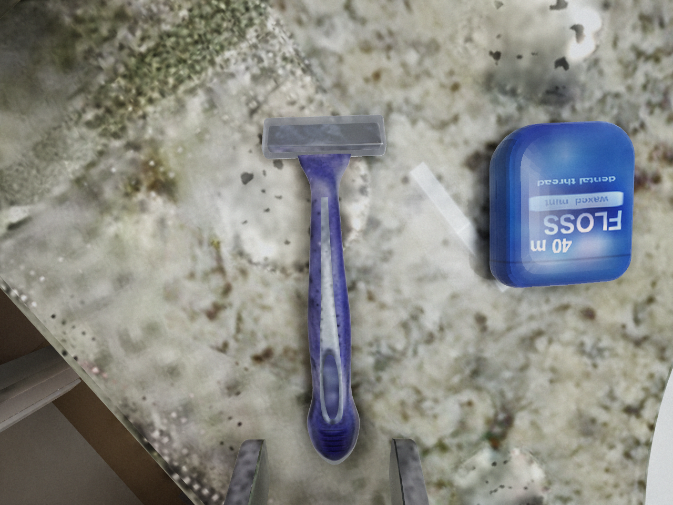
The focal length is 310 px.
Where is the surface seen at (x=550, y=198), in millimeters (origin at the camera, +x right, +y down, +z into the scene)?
(66, -17, 97)

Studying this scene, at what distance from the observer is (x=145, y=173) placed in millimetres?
115

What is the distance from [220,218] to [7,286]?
0.09 m

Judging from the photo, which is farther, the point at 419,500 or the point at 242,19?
the point at 242,19

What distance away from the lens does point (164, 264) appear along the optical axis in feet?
0.38

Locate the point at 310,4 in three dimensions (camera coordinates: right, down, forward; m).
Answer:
(-0.009, -0.087, 0.110)

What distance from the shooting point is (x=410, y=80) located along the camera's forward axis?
11.2 centimetres

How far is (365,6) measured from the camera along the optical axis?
0.362ft

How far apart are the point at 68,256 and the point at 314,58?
4.59 inches

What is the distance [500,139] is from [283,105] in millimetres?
79

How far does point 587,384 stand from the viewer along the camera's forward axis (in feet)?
0.39

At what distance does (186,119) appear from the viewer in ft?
0.37

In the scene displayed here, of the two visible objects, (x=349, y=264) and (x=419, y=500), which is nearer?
(x=419, y=500)

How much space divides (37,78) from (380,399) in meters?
0.17

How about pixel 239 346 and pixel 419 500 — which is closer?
pixel 419 500

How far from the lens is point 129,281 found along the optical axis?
118 mm

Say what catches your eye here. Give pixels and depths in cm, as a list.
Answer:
- blue dental floss box (570, 181): 9.6 cm
- purple disposable razor (326, 285): 9.3 cm

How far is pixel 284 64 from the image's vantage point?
11.2cm
